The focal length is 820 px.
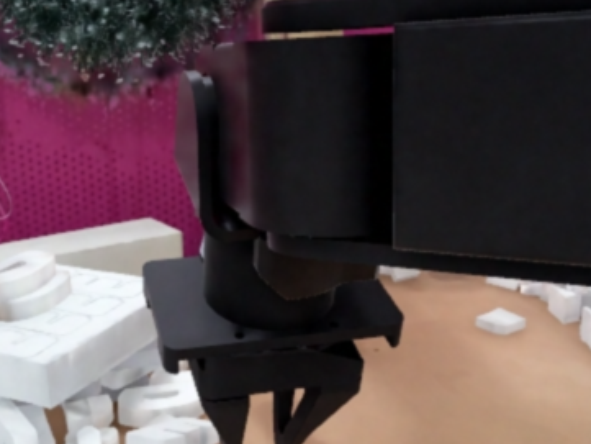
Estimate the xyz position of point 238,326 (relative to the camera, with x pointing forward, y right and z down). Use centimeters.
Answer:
(33.2, -2.4, 4.3)

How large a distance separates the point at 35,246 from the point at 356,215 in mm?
540

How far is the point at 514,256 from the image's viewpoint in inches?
8.60

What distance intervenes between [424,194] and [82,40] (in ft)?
2.048

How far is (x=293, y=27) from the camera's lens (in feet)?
0.785

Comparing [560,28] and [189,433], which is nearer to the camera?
[560,28]

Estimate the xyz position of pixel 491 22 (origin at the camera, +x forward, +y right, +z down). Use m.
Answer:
(0.210, 0.047, -0.049)

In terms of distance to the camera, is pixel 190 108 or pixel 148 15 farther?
pixel 148 15

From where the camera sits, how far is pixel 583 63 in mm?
202

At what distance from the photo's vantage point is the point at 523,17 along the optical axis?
0.207 metres

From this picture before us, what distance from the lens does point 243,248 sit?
31.5cm

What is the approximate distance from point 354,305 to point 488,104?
15.6 centimetres

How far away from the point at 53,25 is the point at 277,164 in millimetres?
593

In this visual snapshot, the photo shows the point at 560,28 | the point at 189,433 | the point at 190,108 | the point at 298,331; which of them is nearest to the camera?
the point at 560,28

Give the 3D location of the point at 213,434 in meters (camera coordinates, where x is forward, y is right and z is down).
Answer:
(0.493, -0.050, 0.129)

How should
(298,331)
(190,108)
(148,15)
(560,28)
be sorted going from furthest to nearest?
(148,15) > (298,331) > (190,108) > (560,28)

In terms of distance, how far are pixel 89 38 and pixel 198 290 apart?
1.626 ft

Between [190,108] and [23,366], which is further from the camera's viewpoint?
[23,366]

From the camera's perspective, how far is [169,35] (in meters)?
0.796

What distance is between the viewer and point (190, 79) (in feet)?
0.962

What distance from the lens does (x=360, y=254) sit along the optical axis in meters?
0.244

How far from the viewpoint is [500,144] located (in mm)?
214

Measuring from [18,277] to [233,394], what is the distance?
0.222 m
